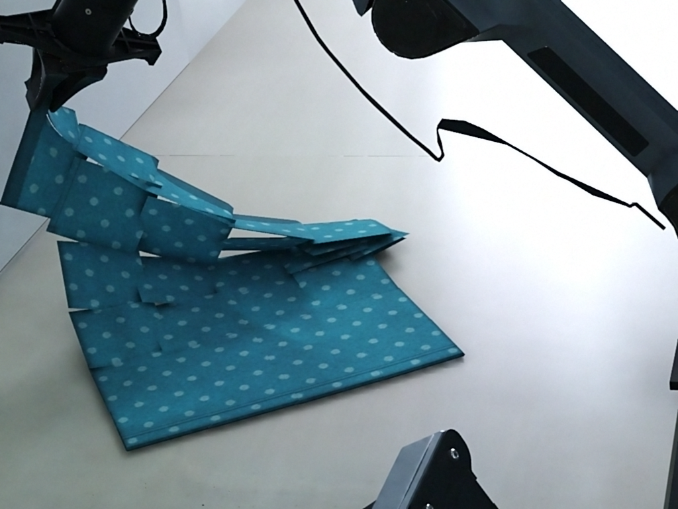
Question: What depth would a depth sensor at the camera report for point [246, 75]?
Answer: Approximately 2.14 m

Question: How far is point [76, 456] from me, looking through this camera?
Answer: Approximately 1.38 m

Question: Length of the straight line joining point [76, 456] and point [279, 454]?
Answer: Approximately 0.17 m

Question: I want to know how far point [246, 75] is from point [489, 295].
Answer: Approximately 0.71 m

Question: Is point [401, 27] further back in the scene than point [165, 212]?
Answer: No

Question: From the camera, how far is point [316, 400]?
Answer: Approximately 1.41 m

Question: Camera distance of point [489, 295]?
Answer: Approximately 1.55 m

